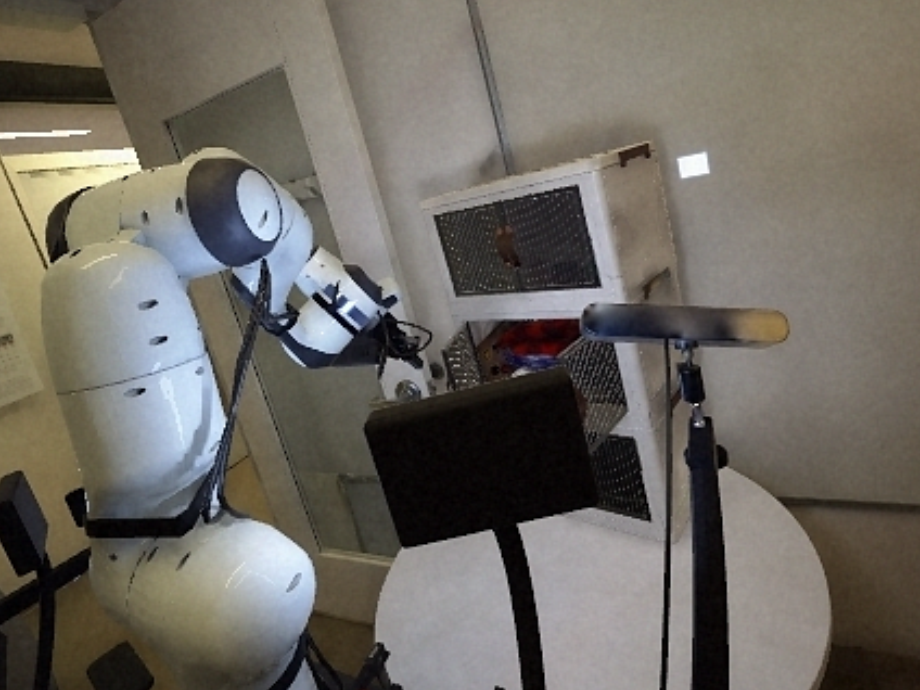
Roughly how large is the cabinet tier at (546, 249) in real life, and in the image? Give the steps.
True span: about 53.5 cm
Edges: (441, 279), (668, 215)
Apparent span = sqrt((668 - 441)^2 + (279 - 215)^2) = 236 px
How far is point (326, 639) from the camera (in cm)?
203.5
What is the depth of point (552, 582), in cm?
108.5
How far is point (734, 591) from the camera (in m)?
0.957
